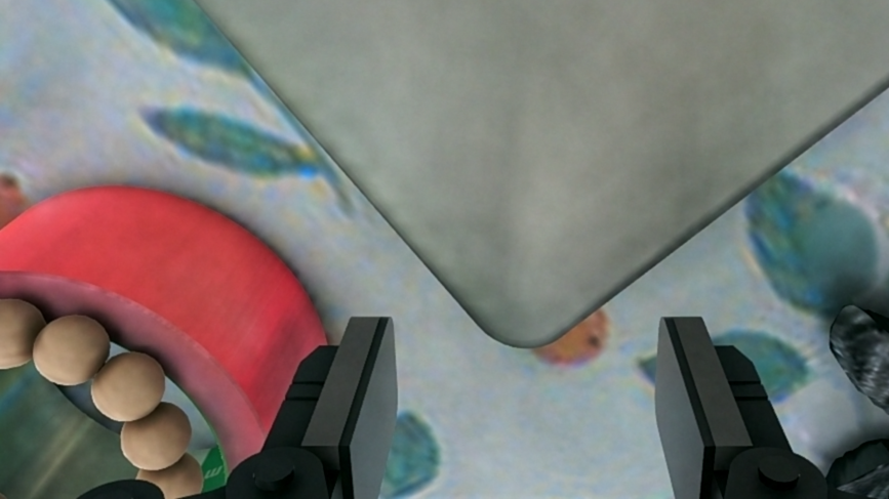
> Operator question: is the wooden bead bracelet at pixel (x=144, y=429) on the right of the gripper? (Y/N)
N
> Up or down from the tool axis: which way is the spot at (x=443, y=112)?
up
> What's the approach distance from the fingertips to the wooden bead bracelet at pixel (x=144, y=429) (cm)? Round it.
3
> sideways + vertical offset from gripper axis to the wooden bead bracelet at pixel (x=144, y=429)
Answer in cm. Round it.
8 left and 3 down
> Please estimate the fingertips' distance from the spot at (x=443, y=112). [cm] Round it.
5
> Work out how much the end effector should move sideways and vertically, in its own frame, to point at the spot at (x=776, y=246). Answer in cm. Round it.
6 right and 1 down
